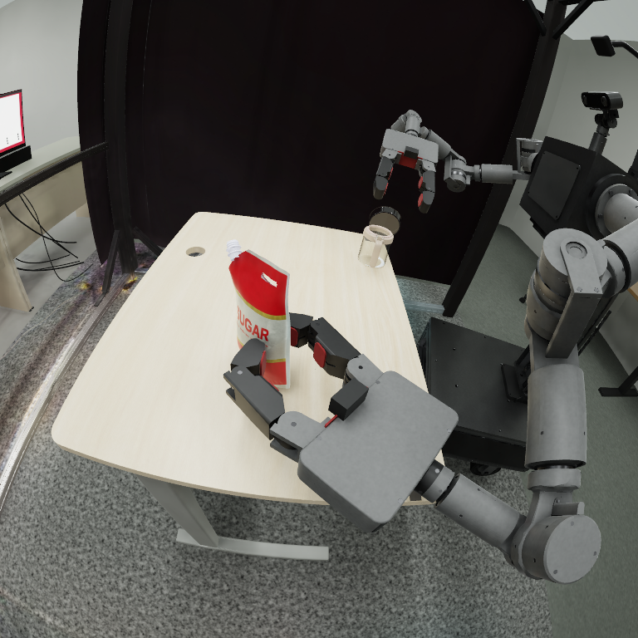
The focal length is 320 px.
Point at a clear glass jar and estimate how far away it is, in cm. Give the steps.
Position in the image: (377, 246)
Edge pixels: (363, 230), (392, 242)
Size in the image = √((392 - 363)² + (242 - 230)²) = 31 px
Actual size ≈ 7.7 cm
Depth = focal length · actual size / size in the image = 320 · 7.7 / 31 = 79.5 cm
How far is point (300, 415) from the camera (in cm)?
33.8
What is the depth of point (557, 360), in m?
0.305
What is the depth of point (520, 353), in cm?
118.9
